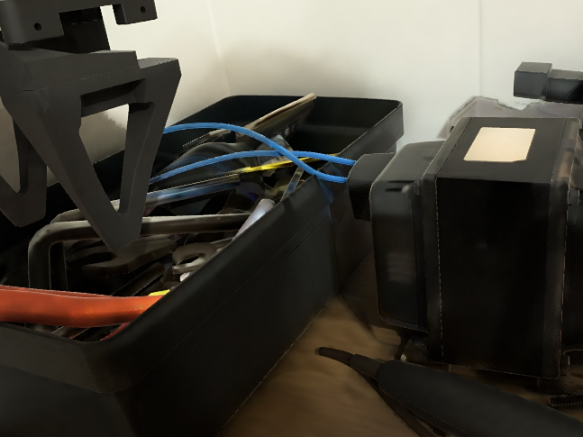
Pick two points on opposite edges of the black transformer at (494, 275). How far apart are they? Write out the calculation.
Actual span ≈ 14.2 cm
Endpoints: (478, 368), (523, 117)
Span in the image = sqrt((523 - 478)^2 + (368 - 117)^2) = 255 px
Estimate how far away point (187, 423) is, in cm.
30.9
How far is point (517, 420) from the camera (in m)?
0.28
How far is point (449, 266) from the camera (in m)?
0.32
